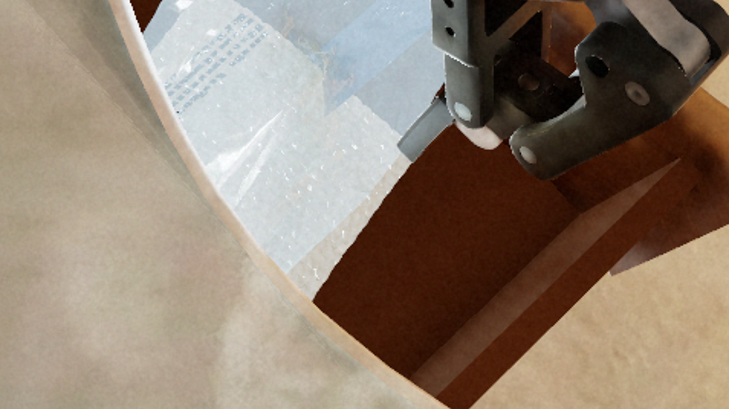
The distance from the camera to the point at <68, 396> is 0.168 m.
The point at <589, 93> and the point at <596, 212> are 0.134 m apart.
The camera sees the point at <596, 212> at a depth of 0.415 m.
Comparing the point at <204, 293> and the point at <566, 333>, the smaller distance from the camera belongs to the point at <204, 293>.
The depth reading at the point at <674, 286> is 0.814 m.
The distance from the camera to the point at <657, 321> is 0.805 m.
